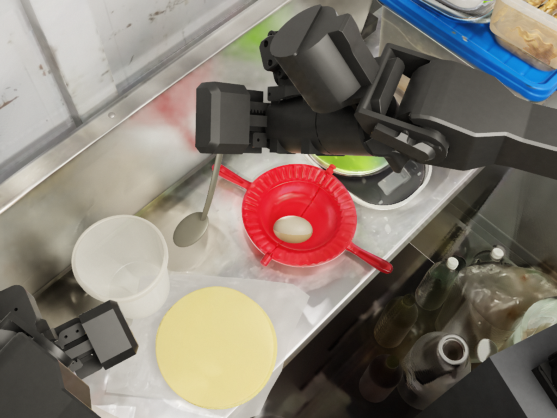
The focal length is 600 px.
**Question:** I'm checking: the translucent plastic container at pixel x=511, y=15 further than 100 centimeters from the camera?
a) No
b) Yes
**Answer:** a

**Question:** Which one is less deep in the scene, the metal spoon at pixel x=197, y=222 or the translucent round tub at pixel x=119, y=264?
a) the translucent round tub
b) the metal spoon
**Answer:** b

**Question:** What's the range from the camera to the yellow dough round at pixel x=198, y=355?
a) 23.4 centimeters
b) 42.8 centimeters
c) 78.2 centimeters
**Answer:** c

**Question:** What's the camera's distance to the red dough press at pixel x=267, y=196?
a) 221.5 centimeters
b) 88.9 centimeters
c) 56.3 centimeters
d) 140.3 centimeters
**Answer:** b

